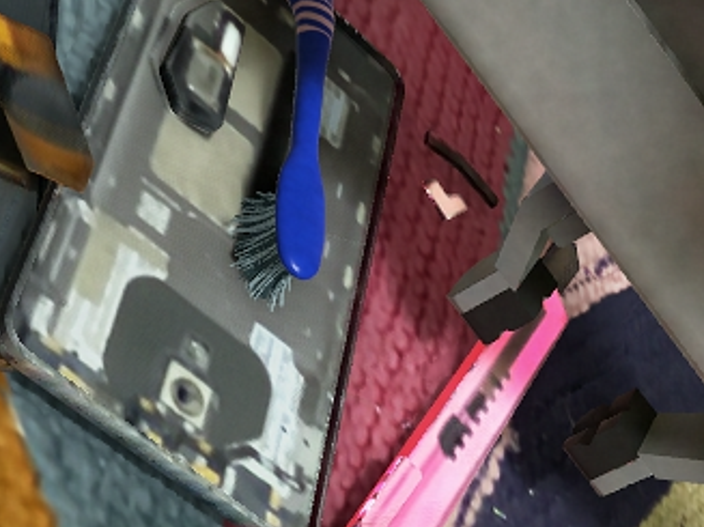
estimated depth of the pink utility knife near x=491, y=399 = 41.6 cm
the point at x=618, y=104 camera distance = 34.8 cm
depth at the point at x=334, y=315 = 39.2 cm
measured depth of the point at x=41, y=119 = 34.0 cm
